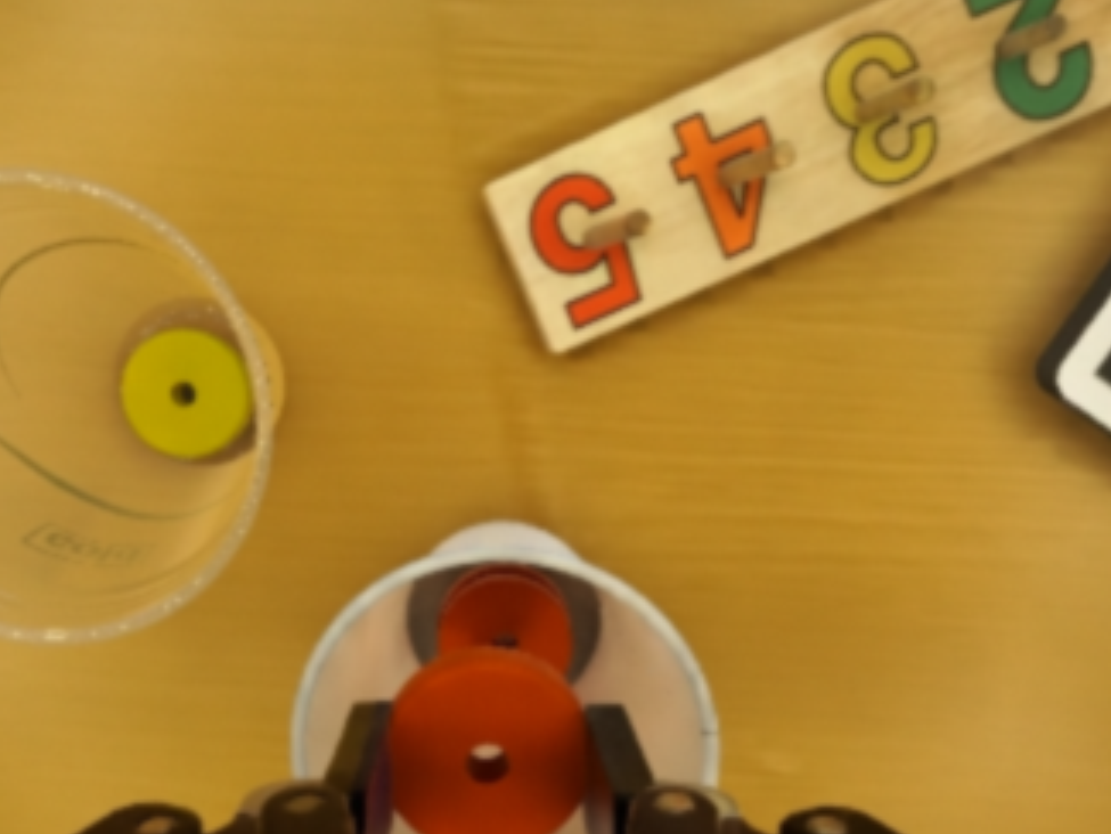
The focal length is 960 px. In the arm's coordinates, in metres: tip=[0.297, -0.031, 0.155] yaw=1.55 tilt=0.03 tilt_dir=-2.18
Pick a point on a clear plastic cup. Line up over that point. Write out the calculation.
Clear plastic cup: at (83, 524)
Where the gripper would land: (492, 608)
Gap right in the picture ≈ -0.104 m
Gap up in the picture ≈ 0.028 m
Picture right, in the arm's axes = (cos(yaw), sin(yaw)) = (cos(1.55), sin(1.55)) = (0.021, 1.000)
Picture up, in the arm's axes = (-sin(yaw), cos(yaw)) = (-1.000, 0.021)
Move = gap right × picture right + gap up × picture up = -0.104 × (0.021, 1.000) + 0.028 × (-1.000, 0.021) = (-0.030, -0.103) m
New position = tip + move = (0.297, -0.031) + (-0.030, -0.103) = (0.267, -0.134) m
Distance to move = √((-0.030)² + (-0.103)²) = 0.107 m
Lined up to begin with (within 0.02 m)? 0.107 ≥ 0.02, so no
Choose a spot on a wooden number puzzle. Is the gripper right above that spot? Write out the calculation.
Wooden number puzzle: at (1006, 32)
Where the gripper would land: (492, 608)
Gap right in the picture ≈ 0.143 m
Gap up in the picture ≈ 0.157 m
Picture right, in the arm's axes = (cos(yaw), sin(yaw)) = (cos(1.55), sin(1.55)) = (0.021, 1.000)
Picture up, in the arm's axes = (-sin(yaw), cos(yaw)) = (-1.000, 0.021)
Move = gap right × picture right + gap up × picture up = 0.143 × (0.021, 1.000) + 0.157 × (-1.000, 0.021) = (-0.154, 0.146) m
New position = tip + move = (0.297, -0.031) + (-0.154, 0.146) = (0.143, 0.115) m
Distance to move = √((-0.154)² + 0.146²) = 0.212 m
Lined up (within 0.02 m)? 0.212 ≥ 0.02, so no
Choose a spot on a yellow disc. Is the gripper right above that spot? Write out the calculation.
Yellow disc: at (210, 367)
Where the gripper would land: (492, 608)
Gap right in the picture ≈ -0.083 m
Gap up in the picture ≈ 0.066 m
Picture right, in the arm's axes = (cos(yaw), sin(yaw)) = (cos(1.55), sin(1.55)) = (0.021, 1.000)
Picture up, in the arm's axes = (-sin(yaw), cos(yaw)) = (-1.000, 0.021)
Move = gap right × picture right + gap up × picture up = -0.083 × (0.021, 1.000) + 0.066 × (-1.000, 0.021) = (-0.068, -0.082) m
New position = tip + move = (0.297, -0.031) + (-0.068, -0.082) = (0.229, -0.113) m
Distance to move = √((-0.068)² + (-0.082)²) = 0.107 m
Lined up (within 0.02 m)? 0.107 ≥ 0.02, so no
